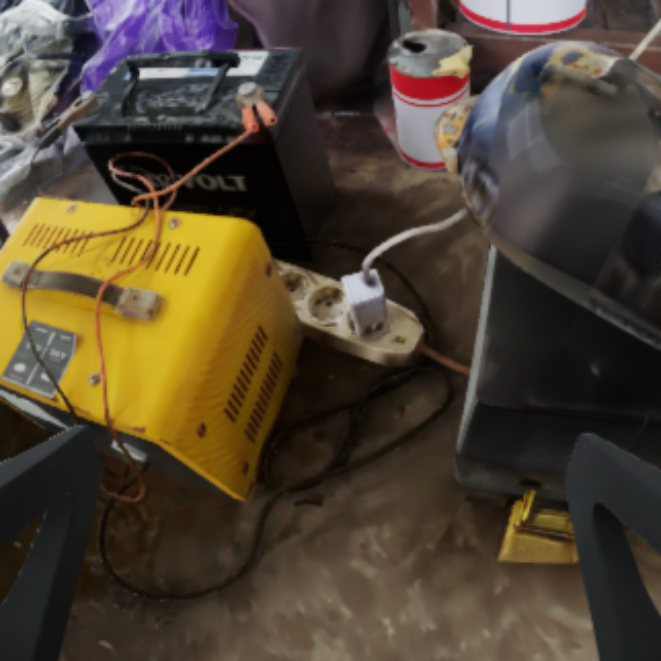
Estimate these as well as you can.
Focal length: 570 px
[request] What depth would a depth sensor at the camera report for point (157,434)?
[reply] 41.4 centimetres.
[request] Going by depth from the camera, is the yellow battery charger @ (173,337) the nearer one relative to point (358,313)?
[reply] Yes.
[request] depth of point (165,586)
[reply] 56.4 centimetres.
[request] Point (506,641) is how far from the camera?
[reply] 47.8 centimetres.
